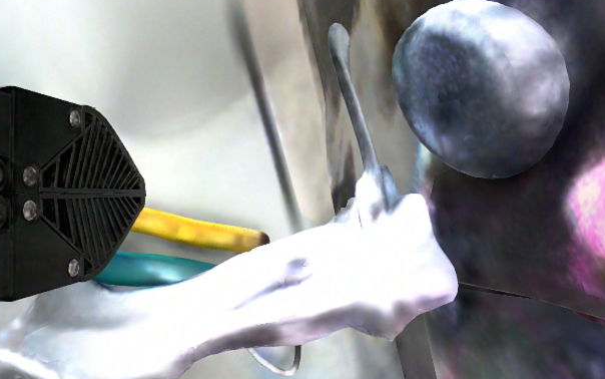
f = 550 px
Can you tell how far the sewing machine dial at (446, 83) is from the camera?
15.5 cm
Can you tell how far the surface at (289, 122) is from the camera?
26.7 cm
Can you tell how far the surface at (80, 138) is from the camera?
15.1 cm
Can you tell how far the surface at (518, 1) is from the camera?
14.7 cm
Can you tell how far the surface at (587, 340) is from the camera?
15.5 cm
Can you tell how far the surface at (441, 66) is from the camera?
15.5 cm
